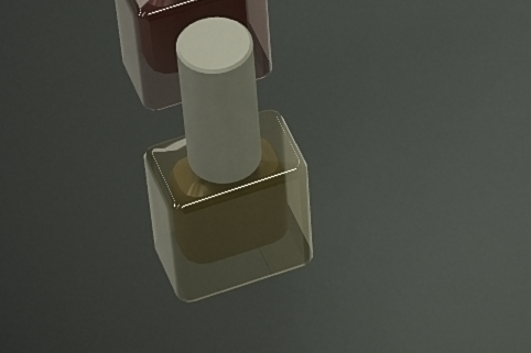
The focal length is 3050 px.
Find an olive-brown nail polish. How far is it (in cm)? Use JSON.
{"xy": [224, 232], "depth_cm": 63.7}
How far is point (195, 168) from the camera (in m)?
0.631
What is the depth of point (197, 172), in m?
0.631
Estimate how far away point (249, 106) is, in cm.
61.8
